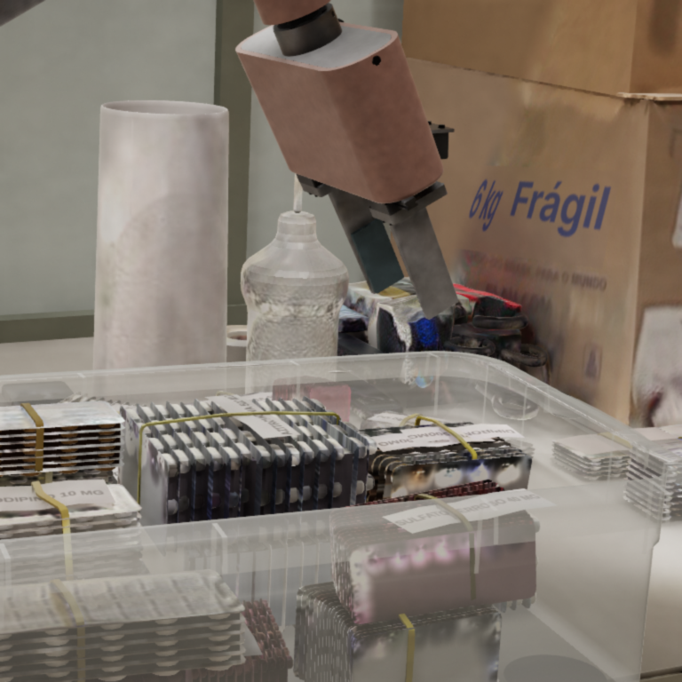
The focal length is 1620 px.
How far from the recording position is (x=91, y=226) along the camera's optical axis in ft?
4.681

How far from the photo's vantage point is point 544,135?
1.242 m

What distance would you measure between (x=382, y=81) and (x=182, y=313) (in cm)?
32.8

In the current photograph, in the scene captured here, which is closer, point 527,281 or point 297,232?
point 297,232

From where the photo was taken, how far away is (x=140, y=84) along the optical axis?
1.417 metres

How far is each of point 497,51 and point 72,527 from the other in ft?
2.245

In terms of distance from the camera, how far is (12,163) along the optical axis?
1.383m

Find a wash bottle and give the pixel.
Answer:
[285, 300]

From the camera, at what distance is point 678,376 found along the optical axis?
1188 millimetres

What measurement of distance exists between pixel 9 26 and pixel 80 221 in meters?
0.179

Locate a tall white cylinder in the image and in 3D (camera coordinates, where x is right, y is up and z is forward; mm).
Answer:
(160,202), at (-124, 94, 1109)

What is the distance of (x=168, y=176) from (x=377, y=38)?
277mm

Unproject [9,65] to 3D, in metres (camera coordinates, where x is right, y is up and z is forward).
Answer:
(-0.278, 0.231, 1.361)

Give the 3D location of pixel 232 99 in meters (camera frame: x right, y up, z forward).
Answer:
(-0.097, 0.214, 1.442)

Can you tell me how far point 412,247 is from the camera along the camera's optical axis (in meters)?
0.929

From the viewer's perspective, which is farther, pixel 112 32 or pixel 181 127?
pixel 112 32

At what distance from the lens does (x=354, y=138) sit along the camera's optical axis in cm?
87.2

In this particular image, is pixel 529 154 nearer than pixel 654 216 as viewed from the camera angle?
No

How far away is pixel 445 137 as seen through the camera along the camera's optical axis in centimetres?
95.3
